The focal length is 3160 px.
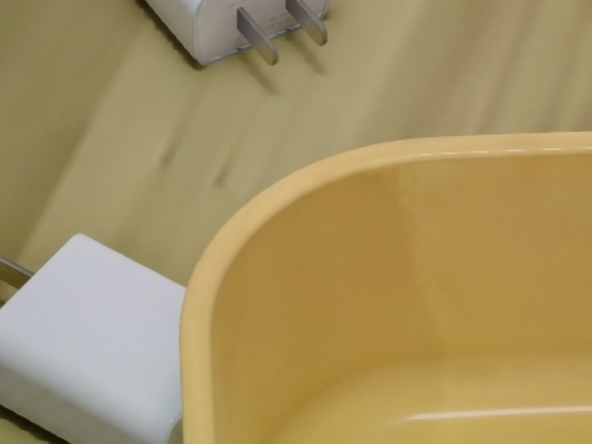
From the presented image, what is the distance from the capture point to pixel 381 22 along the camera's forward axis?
0.72m

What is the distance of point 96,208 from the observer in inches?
26.80

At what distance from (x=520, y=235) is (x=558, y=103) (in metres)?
0.10

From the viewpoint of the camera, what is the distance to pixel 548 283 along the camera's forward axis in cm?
62.6

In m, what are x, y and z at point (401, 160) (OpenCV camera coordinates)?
(0.020, -0.012, 0.602)

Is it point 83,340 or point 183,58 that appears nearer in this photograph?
point 83,340

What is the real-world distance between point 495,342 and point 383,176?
0.05 m

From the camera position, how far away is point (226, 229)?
588 mm

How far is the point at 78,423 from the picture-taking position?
0.62m

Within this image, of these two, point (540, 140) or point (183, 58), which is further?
point (183, 58)

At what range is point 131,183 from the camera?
0.69m

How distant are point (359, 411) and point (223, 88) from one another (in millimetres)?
103

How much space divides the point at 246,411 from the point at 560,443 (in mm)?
70

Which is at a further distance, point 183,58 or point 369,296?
point 183,58

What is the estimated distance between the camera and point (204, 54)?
709 mm

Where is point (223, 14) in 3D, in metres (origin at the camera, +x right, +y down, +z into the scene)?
(-0.016, -0.046, 0.703)

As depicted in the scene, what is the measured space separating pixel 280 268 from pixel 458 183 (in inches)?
1.51

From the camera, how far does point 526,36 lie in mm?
722

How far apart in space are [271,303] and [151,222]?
0.266 feet

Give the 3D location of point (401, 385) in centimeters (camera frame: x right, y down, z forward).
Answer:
(2.1, 3.3, 63.8)

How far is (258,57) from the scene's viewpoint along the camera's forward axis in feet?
2.35
